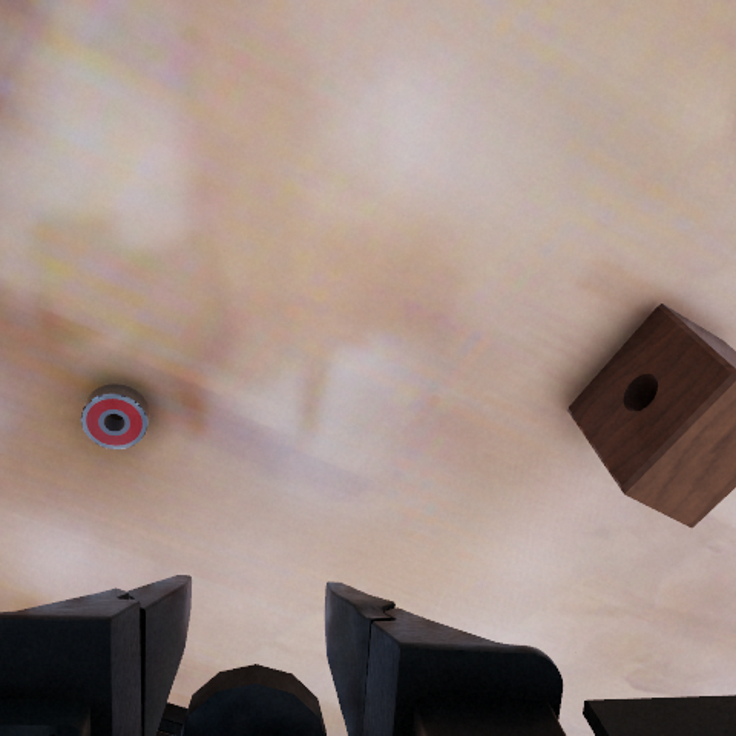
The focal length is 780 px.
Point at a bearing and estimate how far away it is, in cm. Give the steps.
Pixel: (115, 397)
Opposite edges: (82, 408), (147, 424)
Apparent size = sqrt((147 - 82)^2 + (424 - 408)^2) = 67 px
Actual size: about 1.9 cm
Distance from the camera = focal length * actual size / apparent size = 780 * 1.9 / 67 = 22.1 cm
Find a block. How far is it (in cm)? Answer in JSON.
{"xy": [692, 456], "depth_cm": 19.1}
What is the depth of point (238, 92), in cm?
18.6
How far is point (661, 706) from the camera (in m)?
0.127
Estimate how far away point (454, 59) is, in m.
0.183
